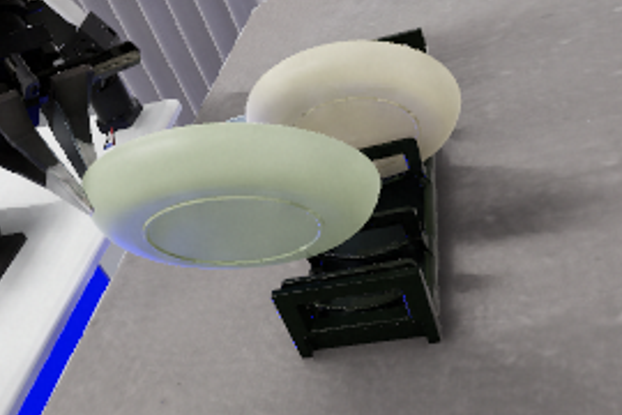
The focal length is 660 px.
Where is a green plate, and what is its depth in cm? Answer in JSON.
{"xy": [183, 174], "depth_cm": 35.7}
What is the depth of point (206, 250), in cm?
45.4
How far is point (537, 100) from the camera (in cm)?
70.3
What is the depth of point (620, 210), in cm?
54.5
